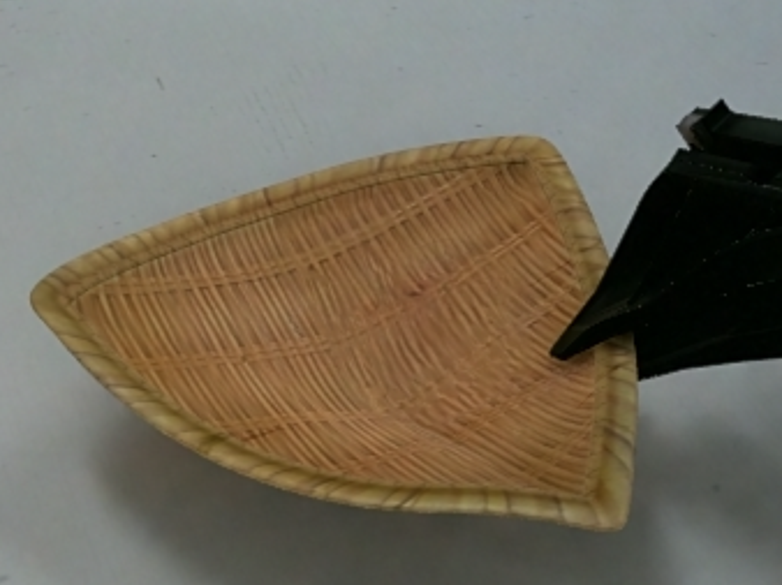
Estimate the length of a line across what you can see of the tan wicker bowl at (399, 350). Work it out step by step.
True span: about 21.7 cm
Opposite edges: (39, 281), (633, 340)
Span in pixels = sqrt((633 - 39)^2 + (340 - 281)^2) = 597 px
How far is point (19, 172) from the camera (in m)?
0.571
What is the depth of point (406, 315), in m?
0.484
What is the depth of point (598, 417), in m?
0.386
